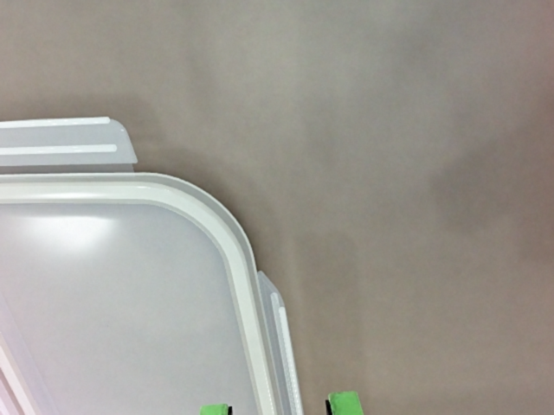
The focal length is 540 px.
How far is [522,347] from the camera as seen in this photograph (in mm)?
187

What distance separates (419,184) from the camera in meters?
0.167

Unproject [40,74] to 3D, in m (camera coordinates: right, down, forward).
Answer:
(-0.080, -0.045, 0.183)

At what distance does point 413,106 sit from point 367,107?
0.013 meters

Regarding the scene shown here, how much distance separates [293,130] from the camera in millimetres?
169

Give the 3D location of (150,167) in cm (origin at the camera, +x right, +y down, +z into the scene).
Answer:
(-4.4, -1.4, 19.0)

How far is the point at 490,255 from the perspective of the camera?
0.173 metres

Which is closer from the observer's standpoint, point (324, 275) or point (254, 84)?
point (254, 84)

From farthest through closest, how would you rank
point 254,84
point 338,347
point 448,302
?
point 338,347 > point 448,302 > point 254,84

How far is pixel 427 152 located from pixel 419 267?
0.042 meters

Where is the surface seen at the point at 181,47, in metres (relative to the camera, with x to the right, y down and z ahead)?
(-0.029, -0.049, 0.165)

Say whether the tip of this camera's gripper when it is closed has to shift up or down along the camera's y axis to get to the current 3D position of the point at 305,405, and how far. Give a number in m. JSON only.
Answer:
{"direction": "down", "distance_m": 0.022}

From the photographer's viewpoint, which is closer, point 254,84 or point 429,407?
point 254,84

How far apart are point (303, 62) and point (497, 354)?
12.2 centimetres

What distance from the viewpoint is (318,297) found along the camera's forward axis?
0.656 feet

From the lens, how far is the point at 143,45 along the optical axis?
0.552 ft

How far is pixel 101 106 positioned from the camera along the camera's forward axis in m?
0.183

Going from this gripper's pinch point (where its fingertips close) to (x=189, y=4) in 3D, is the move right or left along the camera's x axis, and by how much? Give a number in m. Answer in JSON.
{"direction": "left", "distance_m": 0.027}

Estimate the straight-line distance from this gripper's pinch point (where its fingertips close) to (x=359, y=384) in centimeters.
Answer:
7.4

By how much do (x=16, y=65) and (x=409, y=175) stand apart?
5.33 inches

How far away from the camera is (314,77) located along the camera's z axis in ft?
0.522

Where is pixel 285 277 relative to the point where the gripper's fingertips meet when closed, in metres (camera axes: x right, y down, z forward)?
(0.002, -0.037, 0.049)

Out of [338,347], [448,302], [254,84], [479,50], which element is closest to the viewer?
[479,50]

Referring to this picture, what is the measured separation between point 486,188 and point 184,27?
102mm

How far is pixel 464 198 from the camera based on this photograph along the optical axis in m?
0.166

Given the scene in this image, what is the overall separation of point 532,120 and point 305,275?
9.0 cm

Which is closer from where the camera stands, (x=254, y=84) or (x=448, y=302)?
(x=254, y=84)
